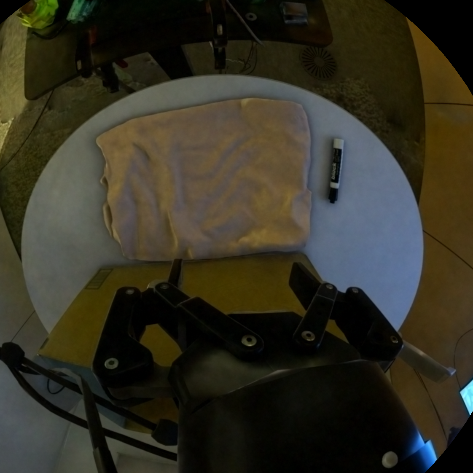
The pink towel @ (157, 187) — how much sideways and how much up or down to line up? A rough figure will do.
Left 0.11 meters, up 0.04 meters.
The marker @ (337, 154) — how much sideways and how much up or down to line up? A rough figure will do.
Right 0.21 meters, up 0.12 meters.
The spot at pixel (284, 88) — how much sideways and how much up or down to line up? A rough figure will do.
Right 0.11 meters, up 0.22 meters.
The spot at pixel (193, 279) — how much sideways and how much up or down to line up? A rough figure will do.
Left 0.04 meters, down 0.12 meters.
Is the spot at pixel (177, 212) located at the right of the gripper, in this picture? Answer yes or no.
No.
